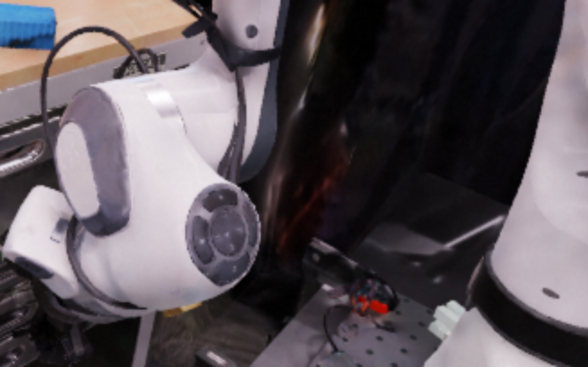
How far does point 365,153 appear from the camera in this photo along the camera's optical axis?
1.878m

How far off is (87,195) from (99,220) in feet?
0.066

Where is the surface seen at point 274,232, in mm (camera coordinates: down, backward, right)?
(115, -2072, -47)

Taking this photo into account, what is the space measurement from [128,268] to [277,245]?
1.489 meters

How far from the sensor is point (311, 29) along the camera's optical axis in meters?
1.762

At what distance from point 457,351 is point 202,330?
1269mm

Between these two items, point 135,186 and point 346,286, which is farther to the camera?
point 346,286

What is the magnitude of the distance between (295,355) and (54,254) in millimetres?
262

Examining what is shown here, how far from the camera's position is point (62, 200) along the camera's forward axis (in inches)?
27.50

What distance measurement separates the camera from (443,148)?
1.856 meters

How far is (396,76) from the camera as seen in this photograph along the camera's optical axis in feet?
5.838

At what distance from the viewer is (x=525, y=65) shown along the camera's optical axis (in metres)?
1.745

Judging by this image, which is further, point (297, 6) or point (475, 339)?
point (297, 6)

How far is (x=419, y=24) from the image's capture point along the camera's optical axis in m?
1.720

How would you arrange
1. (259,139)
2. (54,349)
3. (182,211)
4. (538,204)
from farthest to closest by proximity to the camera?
(54,349) → (259,139) → (538,204) → (182,211)

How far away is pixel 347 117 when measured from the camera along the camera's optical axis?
182.8cm

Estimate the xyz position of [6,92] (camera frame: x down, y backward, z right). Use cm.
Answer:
(-9.1, -87.7, -28.9)
